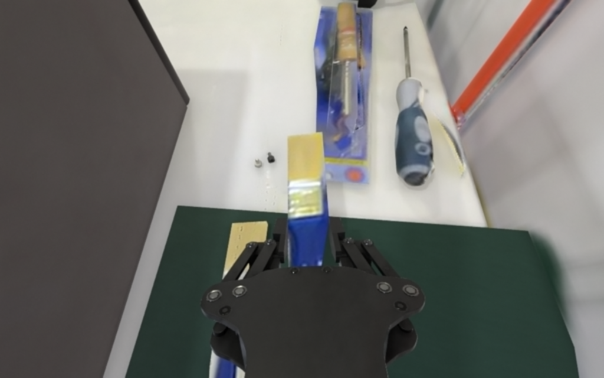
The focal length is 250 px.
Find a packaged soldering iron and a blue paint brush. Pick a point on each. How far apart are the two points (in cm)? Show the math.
Packaged soldering iron: pixel (350, 149), depth ≈ 25.9 cm
Blue paint brush: pixel (302, 152), depth ≈ 20.1 cm
Gap in the image plane ≈ 5.0 cm
Depth gap = 25.9 − 20.1 = 5.8 cm
Distance = √(gap in the image plane² + depth gap²) = √(5.0² + 5.8²) = 7.7 cm
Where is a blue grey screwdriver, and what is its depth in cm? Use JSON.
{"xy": [407, 147], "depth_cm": 22.7}
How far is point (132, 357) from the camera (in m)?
0.182
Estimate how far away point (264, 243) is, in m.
0.145
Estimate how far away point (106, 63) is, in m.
0.173
